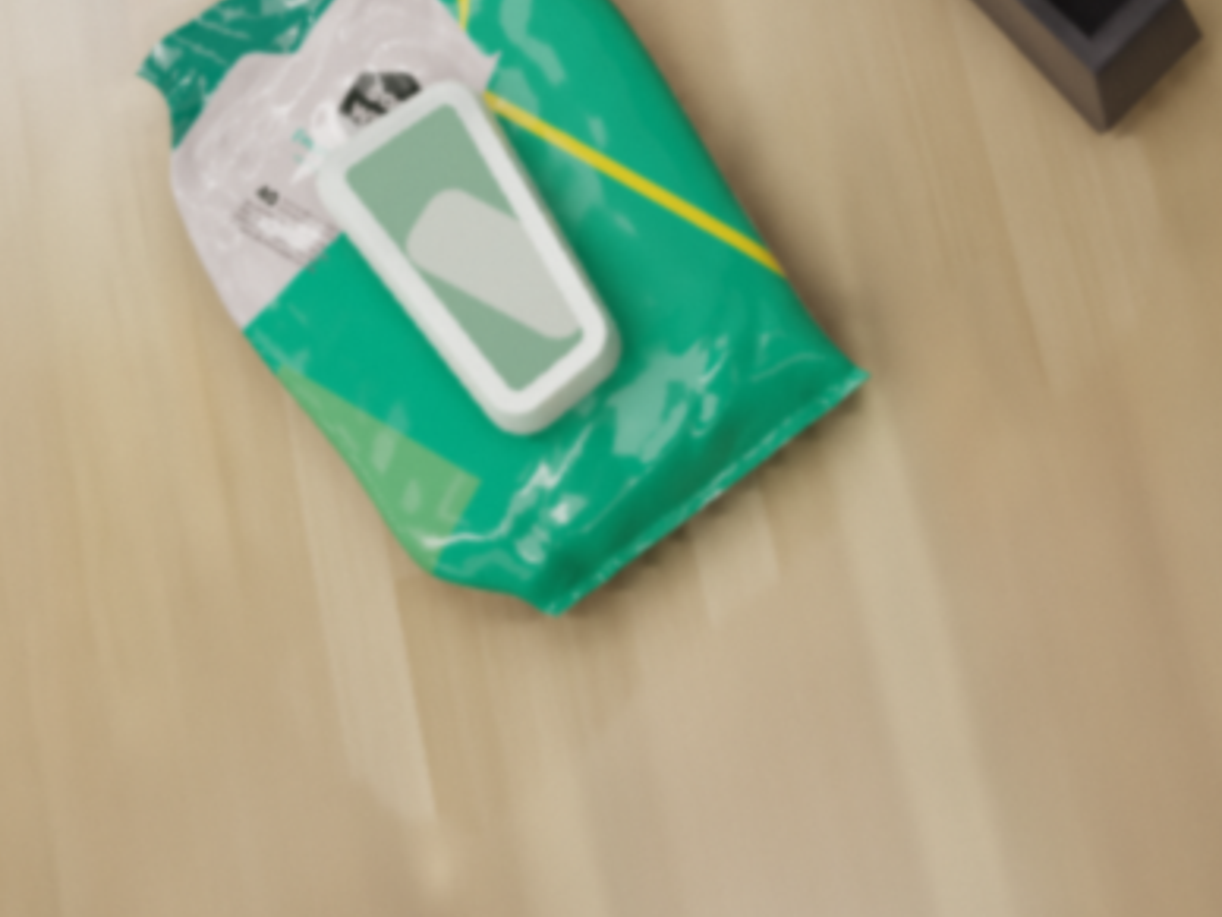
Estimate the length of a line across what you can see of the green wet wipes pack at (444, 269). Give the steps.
Real size ~ 17.0 cm
Edges: (280, 381), (682, 108)
Size in pixels = sqrt((682 - 280)**2 + (381 - 108)**2) = 486 px
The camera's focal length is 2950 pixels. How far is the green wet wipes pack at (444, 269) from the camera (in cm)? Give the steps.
Depth = focal length * real size / size in pixels = 2950 * 17.0 / 486 = 103.2 cm
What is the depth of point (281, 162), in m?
1.05
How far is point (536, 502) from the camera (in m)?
1.00
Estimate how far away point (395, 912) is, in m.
1.01
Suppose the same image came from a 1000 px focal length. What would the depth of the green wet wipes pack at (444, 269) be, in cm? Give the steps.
Depth = focal length * real size / size in pixels = 1000 * 17.0 / 486 = 35.0 cm
